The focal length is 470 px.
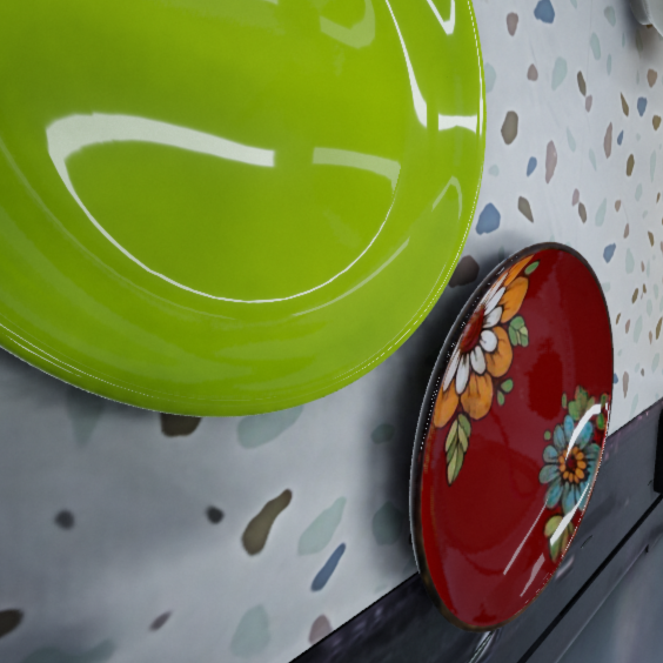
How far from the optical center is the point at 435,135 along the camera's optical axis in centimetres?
14.4

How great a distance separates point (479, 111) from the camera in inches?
5.58

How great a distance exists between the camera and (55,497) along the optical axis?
10.7cm

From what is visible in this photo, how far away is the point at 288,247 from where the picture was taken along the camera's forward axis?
0.123m

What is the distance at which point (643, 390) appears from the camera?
0.345 meters

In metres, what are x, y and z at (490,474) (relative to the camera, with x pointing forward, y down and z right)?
(0.201, 0.058, 0.069)

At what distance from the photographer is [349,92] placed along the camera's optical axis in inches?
4.93

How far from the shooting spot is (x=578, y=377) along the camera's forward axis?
23.9 centimetres

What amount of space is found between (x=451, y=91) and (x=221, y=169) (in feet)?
0.271

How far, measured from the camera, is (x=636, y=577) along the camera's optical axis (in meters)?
0.375

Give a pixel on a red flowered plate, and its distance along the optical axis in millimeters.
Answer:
(526, 430), 215 millimeters

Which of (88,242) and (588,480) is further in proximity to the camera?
(588,480)

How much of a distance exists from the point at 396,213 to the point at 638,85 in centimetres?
24.5

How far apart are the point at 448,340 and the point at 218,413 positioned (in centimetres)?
7.9

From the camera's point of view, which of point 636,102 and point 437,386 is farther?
point 636,102

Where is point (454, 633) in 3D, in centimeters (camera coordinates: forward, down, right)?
(21.2, 12.6, 5.5)

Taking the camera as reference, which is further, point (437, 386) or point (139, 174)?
point (437, 386)

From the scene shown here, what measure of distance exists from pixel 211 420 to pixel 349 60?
0.104 meters
